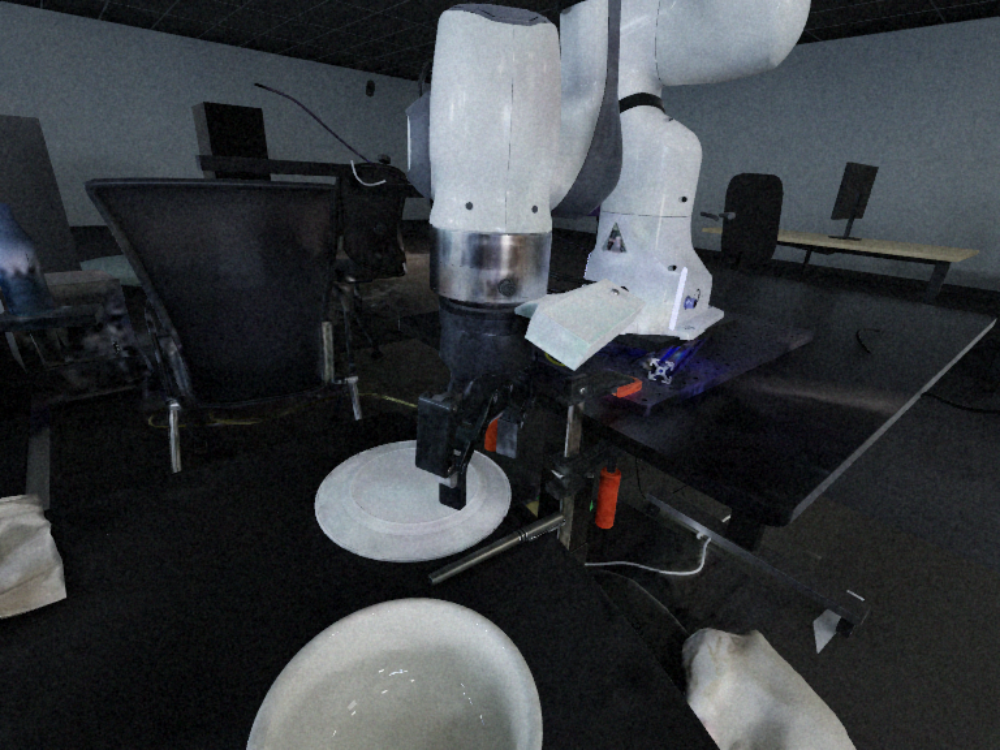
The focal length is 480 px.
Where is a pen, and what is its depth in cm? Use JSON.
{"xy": [509, 539], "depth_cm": 40.8}
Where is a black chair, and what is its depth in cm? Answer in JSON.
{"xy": [225, 344], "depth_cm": 127.7}
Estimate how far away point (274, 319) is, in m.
1.31
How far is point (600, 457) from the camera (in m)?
0.52
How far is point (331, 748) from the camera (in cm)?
25.0
